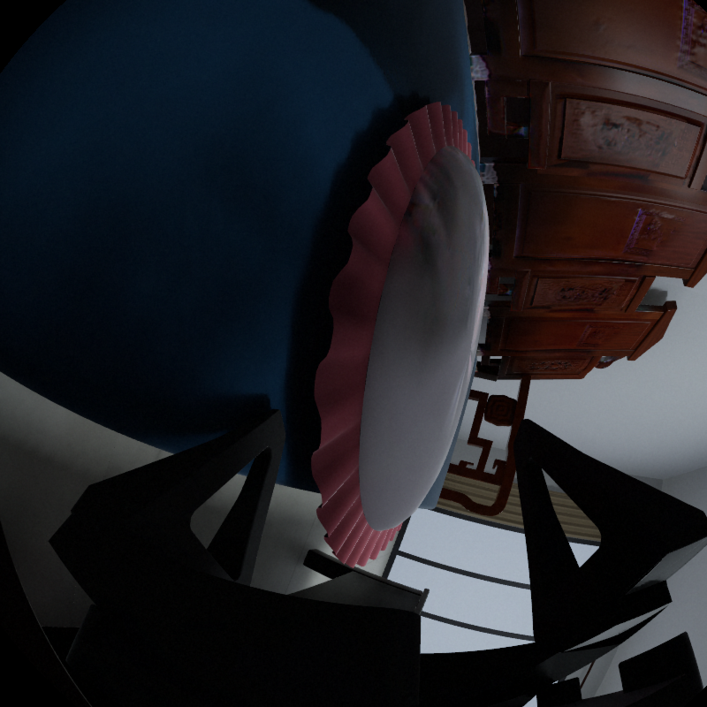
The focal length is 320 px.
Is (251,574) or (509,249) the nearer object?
(251,574)

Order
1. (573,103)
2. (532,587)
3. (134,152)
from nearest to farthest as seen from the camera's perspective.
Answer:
(134,152)
(532,587)
(573,103)

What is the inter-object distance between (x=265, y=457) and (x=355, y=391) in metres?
0.05

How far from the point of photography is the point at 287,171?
0.10 metres

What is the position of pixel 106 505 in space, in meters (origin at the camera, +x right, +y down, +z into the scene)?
(-0.049, 0.030, 0.046)

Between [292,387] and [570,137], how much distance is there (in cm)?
58.0

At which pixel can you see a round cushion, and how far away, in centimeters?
(422, 254), 15.0 centimeters

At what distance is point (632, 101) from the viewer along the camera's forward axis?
259 millimetres

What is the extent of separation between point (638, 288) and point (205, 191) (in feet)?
3.18

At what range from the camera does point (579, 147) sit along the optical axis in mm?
372

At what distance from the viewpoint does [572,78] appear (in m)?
0.28

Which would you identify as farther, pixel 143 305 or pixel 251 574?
pixel 251 574

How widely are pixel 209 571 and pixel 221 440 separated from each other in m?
0.04

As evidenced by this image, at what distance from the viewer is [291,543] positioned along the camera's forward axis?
0.99 m

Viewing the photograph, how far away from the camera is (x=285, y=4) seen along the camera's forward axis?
2.46 inches

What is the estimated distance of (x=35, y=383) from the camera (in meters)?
0.05

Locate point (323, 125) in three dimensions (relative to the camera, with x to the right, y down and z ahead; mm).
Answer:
(-14, -90, 106)

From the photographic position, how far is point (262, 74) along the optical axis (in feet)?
0.24
